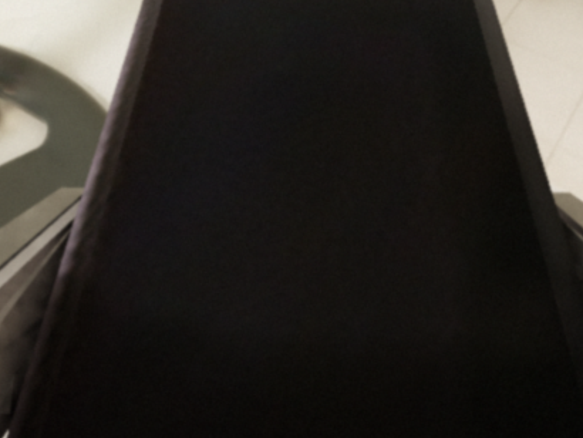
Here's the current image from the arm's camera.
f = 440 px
The distance from the camera to point (36, 73) is fifteen inches.
By my estimate, point (268, 33) is three inches from the camera.
In camera coordinates, point (158, 204) has a depth of two inches.
In camera coordinates, point (332, 306) has a depth of two inches.
Point (144, 12) has a depth from the camera of three inches.
